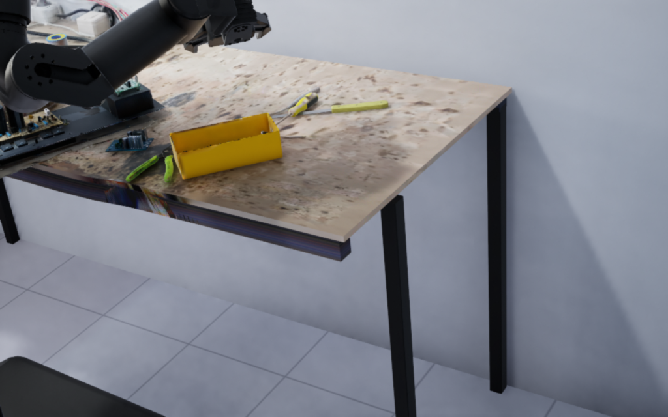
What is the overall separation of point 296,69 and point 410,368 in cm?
70.2

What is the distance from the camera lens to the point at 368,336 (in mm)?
2512

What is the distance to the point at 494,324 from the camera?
221.9cm

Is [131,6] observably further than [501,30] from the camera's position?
Yes

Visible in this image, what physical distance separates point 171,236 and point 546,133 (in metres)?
1.195

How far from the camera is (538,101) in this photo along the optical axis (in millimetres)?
1938

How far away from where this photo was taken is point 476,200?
213.0 cm

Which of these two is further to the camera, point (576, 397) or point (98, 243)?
point (98, 243)

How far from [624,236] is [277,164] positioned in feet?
2.343

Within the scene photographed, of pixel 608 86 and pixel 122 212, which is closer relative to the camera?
pixel 608 86

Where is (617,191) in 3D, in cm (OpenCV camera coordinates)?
(54.5, -3.3, 193.5)

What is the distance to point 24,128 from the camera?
193.8 centimetres

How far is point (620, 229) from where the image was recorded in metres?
1.971

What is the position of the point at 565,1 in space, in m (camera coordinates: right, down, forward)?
(0.417, -0.373, 1.812)

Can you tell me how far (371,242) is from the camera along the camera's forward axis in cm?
235.6

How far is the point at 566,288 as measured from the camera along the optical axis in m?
2.108

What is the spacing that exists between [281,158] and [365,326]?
0.838m
